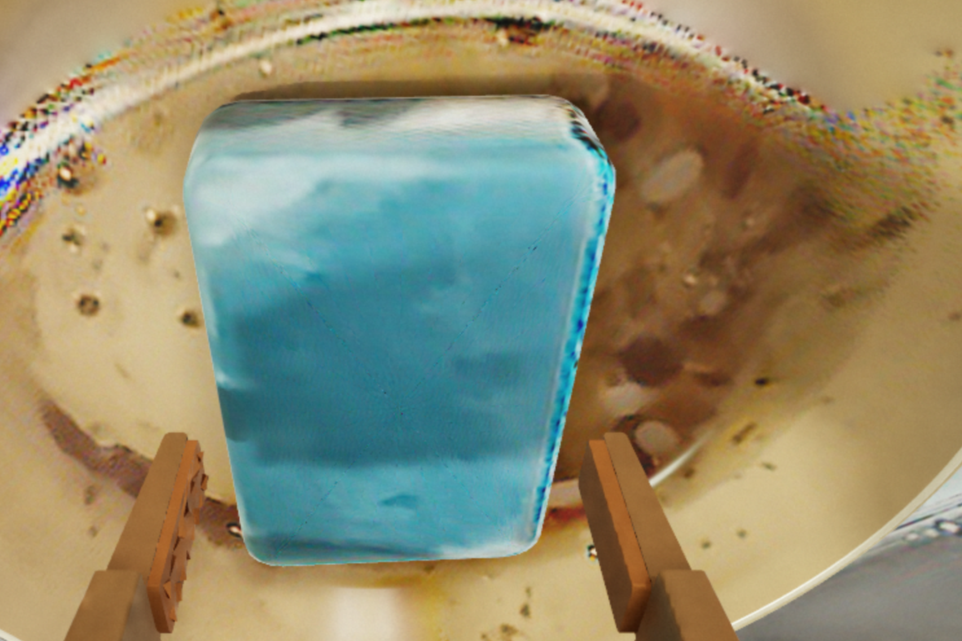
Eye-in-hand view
Q: check: width of the blue sponge < 1 in? Answer yes or no.
A: no
Q: Checking: how far is the blue sponge from my camera right now?
A: Depth: 5.4 in.
